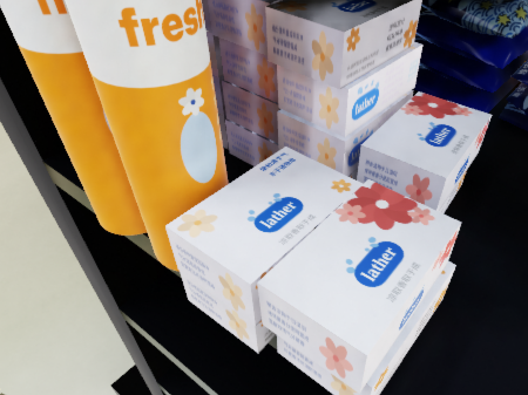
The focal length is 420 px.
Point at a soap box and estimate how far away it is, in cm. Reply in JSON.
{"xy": [342, 324], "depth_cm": 18.0}
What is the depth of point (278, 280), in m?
0.195
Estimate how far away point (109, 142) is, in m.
0.252
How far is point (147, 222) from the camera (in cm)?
25.9
